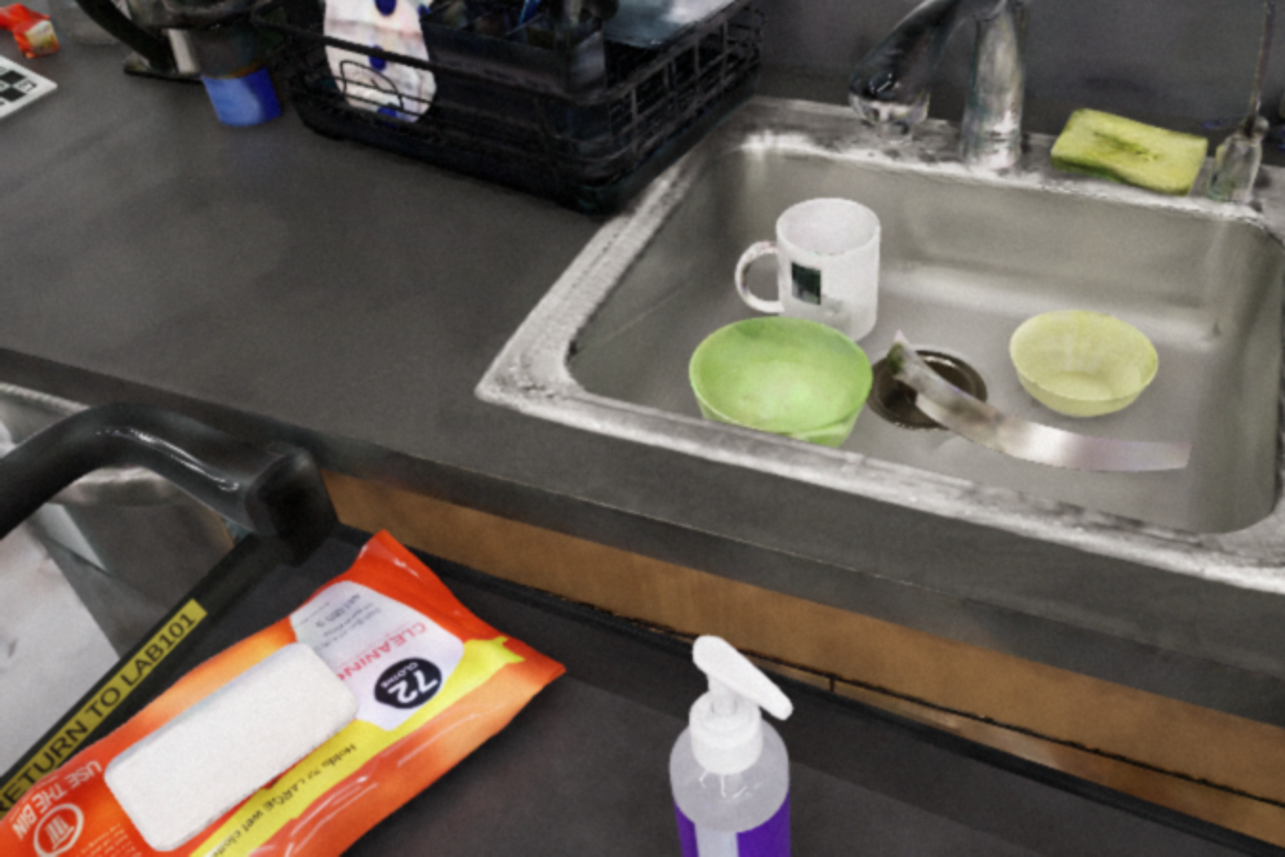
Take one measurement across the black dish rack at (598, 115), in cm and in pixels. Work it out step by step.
Physical size ≈ 42.1 cm
Edges: (289, 97), (753, 95)
Apparent size = √((753 − 289)² + (97 − 95)²) = 464 px
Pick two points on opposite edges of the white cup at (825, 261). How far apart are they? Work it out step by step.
Physical size ≈ 10.4 cm
Edges: (760, 241), (877, 278)
Apparent size = √((877 − 760)² + (278 − 241)²) = 123 px
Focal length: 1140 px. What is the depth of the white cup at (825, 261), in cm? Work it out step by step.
Depth = focal length × physical size ÷ apparent size = 1140 × 10.4 ÷ 123 = 96.4 cm
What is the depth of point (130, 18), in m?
1.130
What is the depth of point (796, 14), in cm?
111.0
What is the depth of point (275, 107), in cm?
109.7
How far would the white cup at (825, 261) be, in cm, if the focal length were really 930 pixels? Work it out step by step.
Depth = focal length × physical size ÷ apparent size = 930 × 10.4 ÷ 123 = 78.6 cm
